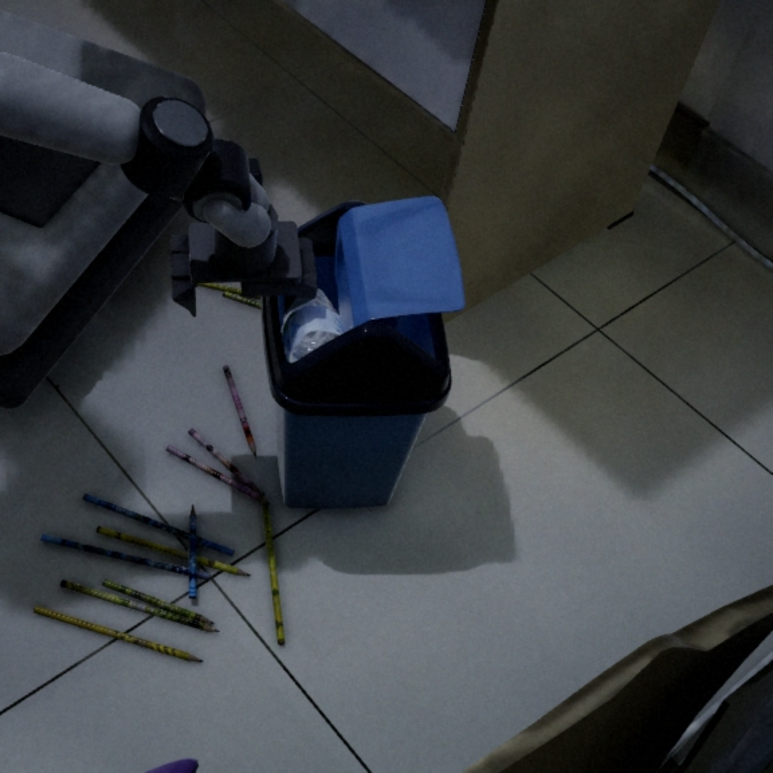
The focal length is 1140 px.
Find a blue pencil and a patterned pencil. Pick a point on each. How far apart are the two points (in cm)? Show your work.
Blue pencil: pixel (137, 560), depth ≈ 120.2 cm
Patterned pencil: pixel (75, 587), depth ≈ 117.9 cm
Gap in the image plane ≈ 6.6 cm
Depth gap = 120.2 - 117.9 = 2.3 cm
Distance = √(gap in the image plane² + depth gap²) = √(6.6² + 2.3²) = 7.0 cm
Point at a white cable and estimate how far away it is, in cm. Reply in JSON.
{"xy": [709, 212], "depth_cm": 157.1}
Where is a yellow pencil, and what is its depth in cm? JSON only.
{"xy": [278, 607], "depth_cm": 117.4}
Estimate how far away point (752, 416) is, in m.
1.37
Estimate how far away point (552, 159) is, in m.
1.31
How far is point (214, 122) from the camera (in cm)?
165.8
